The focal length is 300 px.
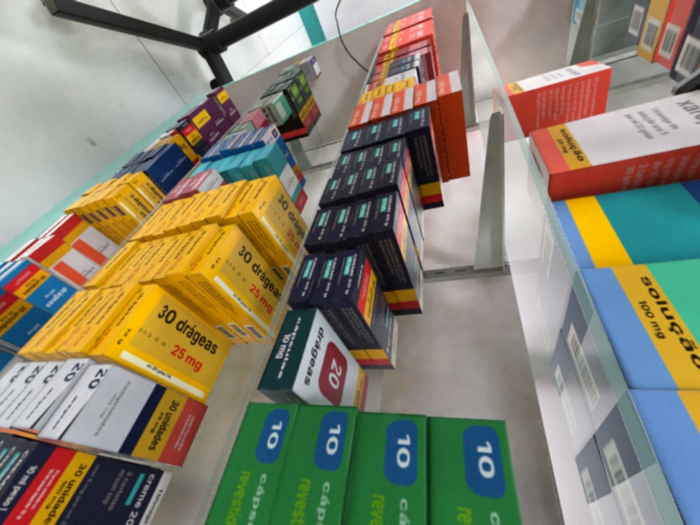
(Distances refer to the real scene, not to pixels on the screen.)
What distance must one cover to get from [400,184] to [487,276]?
0.290m

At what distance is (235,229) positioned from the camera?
357mm

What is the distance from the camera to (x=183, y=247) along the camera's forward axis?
35.8 cm

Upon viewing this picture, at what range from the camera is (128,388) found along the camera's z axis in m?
0.260

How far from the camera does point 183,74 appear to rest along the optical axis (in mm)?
1042

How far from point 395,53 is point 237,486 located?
0.698 metres

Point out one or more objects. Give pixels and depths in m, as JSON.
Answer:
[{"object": "red boxes", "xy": [391, 45], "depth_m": 0.616}, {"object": "orange white boxes", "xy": [404, 101], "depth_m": 0.375}]

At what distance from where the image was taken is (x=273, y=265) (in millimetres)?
419

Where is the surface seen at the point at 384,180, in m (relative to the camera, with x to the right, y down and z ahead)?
(0.032, -0.074, 0.265)

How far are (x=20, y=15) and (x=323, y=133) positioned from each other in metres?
0.743

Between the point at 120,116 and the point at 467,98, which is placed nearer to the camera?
the point at 467,98

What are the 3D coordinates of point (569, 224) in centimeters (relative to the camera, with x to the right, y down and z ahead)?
(14.0, -2.4, 18.1)

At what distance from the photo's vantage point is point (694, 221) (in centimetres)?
15.3

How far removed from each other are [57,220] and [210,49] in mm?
800

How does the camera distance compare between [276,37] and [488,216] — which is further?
[276,37]

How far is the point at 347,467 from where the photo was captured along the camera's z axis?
0.134 meters

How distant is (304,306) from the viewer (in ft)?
0.724

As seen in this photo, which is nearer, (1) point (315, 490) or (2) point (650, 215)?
(1) point (315, 490)
